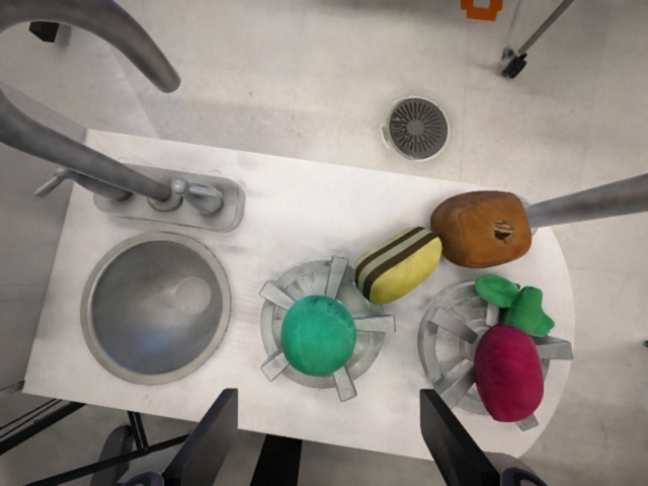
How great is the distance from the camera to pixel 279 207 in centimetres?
23.1

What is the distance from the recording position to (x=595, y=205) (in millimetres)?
151

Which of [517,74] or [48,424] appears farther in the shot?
[517,74]

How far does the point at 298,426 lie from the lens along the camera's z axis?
0.693 ft

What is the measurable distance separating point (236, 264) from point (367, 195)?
0.551ft

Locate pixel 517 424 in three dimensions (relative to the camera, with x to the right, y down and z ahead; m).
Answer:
(0.183, 0.171, 0.189)

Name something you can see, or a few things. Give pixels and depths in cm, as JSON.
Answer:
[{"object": "tap knob", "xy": [211, 205], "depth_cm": 19.8}, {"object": "sink bowl", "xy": [144, 337], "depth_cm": 24.9}, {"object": "magenta beet toy", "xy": [502, 372], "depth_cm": 15.5}, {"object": "brown rounded block", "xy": [470, 241], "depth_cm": 17.4}, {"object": "green round toy", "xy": [317, 325], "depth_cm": 14.8}]

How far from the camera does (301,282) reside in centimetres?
22.1

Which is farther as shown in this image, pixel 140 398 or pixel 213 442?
pixel 140 398

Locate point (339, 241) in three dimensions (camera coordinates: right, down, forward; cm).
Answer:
(1.8, -0.2, 22.7)

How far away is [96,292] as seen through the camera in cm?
22.3

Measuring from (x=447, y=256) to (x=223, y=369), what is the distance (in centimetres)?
26.3

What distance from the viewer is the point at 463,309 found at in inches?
8.54

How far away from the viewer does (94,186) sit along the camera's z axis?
0.616 ft

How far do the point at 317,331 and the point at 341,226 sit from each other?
12.0cm

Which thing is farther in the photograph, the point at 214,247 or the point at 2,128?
the point at 214,247

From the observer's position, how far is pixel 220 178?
218 mm

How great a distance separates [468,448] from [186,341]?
29.9 cm
